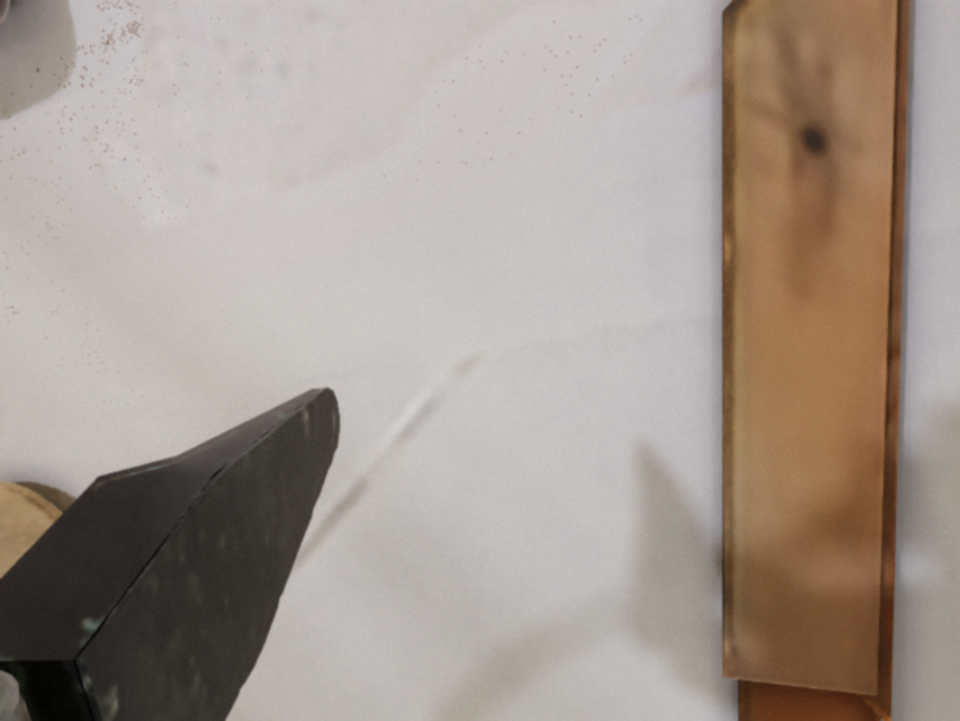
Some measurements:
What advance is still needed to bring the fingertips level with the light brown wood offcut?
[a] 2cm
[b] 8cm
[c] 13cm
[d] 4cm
b
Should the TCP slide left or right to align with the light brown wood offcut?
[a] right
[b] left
a
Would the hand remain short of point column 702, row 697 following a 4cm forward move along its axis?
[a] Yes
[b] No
a
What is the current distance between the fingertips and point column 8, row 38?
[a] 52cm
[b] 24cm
b
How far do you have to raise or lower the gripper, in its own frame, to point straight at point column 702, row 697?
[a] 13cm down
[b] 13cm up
a
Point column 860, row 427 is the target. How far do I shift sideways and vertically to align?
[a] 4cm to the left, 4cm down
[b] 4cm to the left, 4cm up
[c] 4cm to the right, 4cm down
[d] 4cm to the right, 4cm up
c
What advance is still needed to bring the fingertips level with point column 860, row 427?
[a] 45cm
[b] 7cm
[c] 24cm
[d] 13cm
b
